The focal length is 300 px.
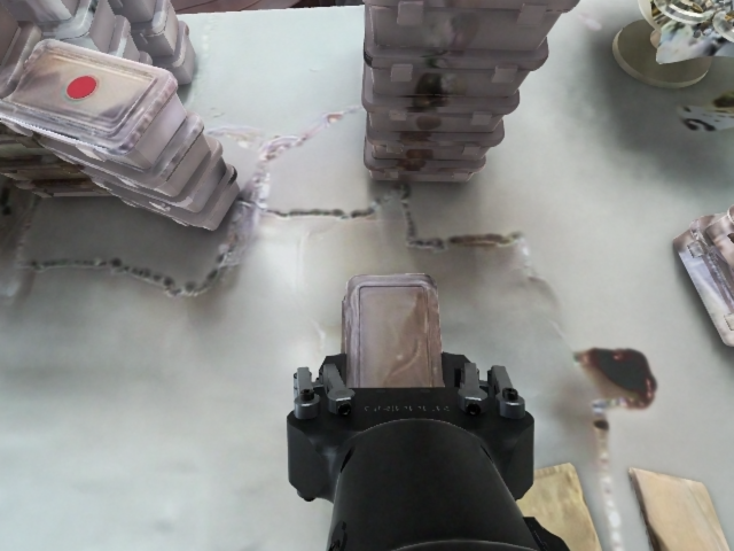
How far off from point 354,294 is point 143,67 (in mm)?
206

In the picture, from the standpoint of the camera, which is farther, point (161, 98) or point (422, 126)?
point (422, 126)

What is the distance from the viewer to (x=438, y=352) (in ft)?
0.669

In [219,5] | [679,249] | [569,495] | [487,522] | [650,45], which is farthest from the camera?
[219,5]

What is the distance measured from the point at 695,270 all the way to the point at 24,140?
21.54 inches

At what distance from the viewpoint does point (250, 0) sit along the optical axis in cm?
85.5

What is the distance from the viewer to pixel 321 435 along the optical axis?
0.333 ft

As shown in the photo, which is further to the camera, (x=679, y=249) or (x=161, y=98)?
(x=679, y=249)

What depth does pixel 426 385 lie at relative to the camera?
19.8 centimetres

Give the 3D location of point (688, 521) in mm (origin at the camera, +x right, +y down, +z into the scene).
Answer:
(227, 174, 209)

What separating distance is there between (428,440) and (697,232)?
317mm

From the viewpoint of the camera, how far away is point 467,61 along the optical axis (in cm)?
18.0

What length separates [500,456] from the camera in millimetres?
95

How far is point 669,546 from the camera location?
205 millimetres

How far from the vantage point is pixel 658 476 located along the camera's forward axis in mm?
218

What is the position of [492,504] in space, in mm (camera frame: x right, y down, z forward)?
(25, 45, 59)

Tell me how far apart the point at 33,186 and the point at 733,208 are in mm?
588
